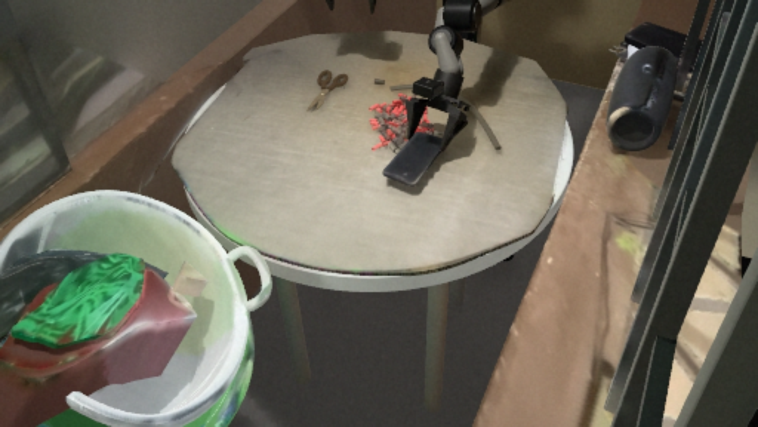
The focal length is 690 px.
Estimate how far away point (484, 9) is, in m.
1.355
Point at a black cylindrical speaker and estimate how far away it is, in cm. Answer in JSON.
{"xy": [638, 104], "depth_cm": 109.3}
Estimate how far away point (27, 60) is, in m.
1.177
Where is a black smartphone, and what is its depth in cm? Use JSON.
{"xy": [403, 166], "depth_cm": 130.5}
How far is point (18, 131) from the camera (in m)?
1.200
